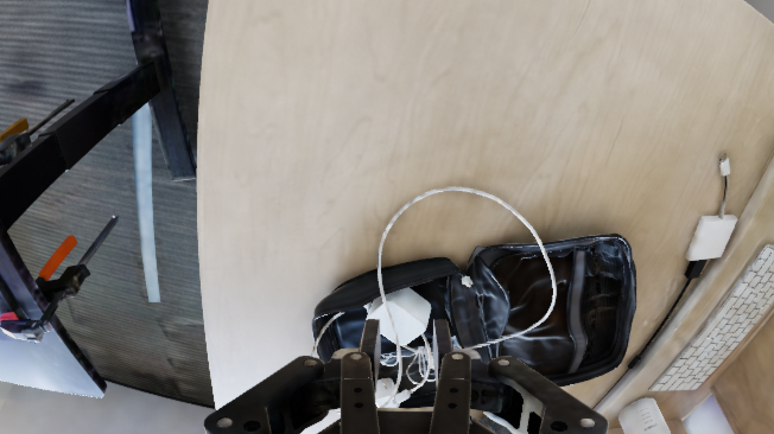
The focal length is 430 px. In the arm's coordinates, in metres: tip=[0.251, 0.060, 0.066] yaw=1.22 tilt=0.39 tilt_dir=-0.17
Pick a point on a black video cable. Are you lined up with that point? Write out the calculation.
Black video cable: pixel (691, 274)
Going straight down, the gripper lands at: (393, 188)
Gap right in the picture: about 0.337 m
Gap up in the picture: about -0.121 m
Picture right, in the arm's axes = (cos(yaw), sin(yaw)) = (cos(1.22), sin(1.22)) = (0.344, 0.939)
Picture up, in the arm's axes = (-sin(yaw), cos(yaw)) = (-0.939, 0.344)
Move = gap right * picture right + gap up * picture up = 0.337 * (0.344, 0.939) + (-0.121) * (-0.939, 0.344) = (0.230, 0.275) m
Target = tip + move = (0.251, 0.060) + (0.230, 0.275) = (0.481, 0.335) m
Length of the move = sqrt(0.230^2 + 0.275^2) = 0.359 m
Lined up (within 0.02 m)? 0.359 >= 0.02, so no
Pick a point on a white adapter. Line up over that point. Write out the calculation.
White adapter: pixel (714, 227)
Going straight down, the gripper lands at: (393, 188)
Gap right in the picture: about 0.339 m
Gap up in the picture: about -0.055 m
Picture right, in the arm's axes = (cos(yaw), sin(yaw)) = (cos(1.22), sin(1.22)) = (0.344, 0.939)
Picture up, in the arm's axes = (-sin(yaw), cos(yaw)) = (-0.939, 0.344)
Move = gap right * picture right + gap up * picture up = 0.339 * (0.344, 0.939) + (-0.055) * (-0.939, 0.344) = (0.168, 0.299) m
Target = tip + move = (0.251, 0.060) + (0.168, 0.299) = (0.419, 0.359) m
Length of the move = sqrt(0.168^2 + 0.299^2) = 0.343 m
Already lined up (within 0.02 m)? 0.343 >= 0.02, so no
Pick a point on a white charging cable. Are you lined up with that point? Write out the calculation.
White charging cable: pixel (403, 395)
Going straight down, the gripper lands at: (393, 188)
Gap right in the picture: about 0.003 m
Gap up in the picture: about -0.246 m
Picture right, in the arm's axes = (cos(yaw), sin(yaw)) = (cos(1.22), sin(1.22)) = (0.344, 0.939)
Picture up, in the arm's axes = (-sin(yaw), cos(yaw)) = (-0.939, 0.344)
Move = gap right * picture right + gap up * picture up = 0.003 * (0.344, 0.939) + (-0.246) * (-0.939, 0.344) = (0.232, -0.082) m
Target = tip + move = (0.251, 0.060) + (0.232, -0.082) = (0.483, -0.022) m
Length of the move = sqrt(0.232^2 + (-0.082)^2) = 0.246 m
Lined up (within 0.02 m)? 0.246 >= 0.02, so no
